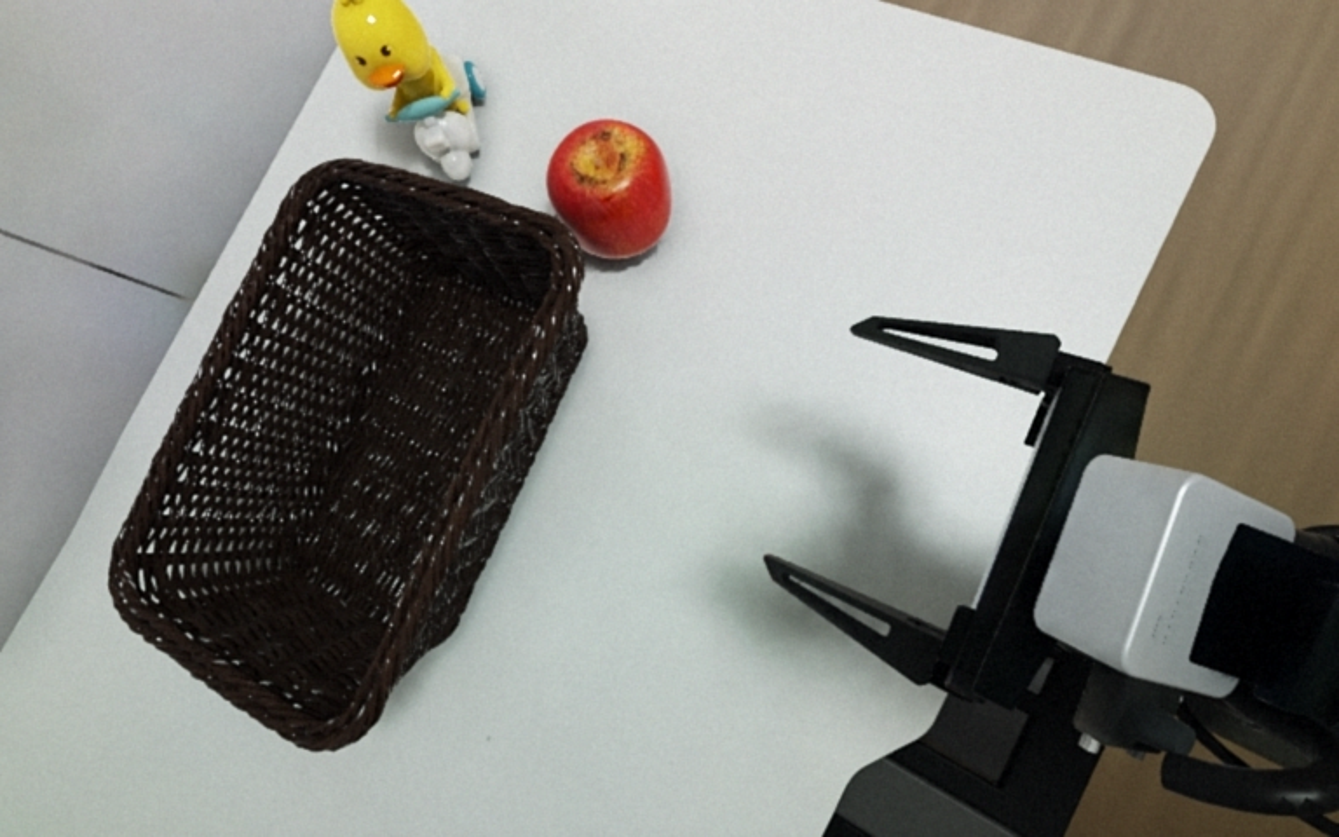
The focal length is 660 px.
need width of the brown basket
(A) 0.60 m
(B) 0.34 m
(C) 0.20 m
C

Who's farther from the camera here, the yellow duck toy or the red fruit?
(A) the red fruit
(B) the yellow duck toy
B

How long is the brown basket in actual size?
(A) 0.30 m
(B) 0.47 m
A

What's the z-distance of the brown basket from the camera?
(A) 0.39 m
(B) 0.60 m
A

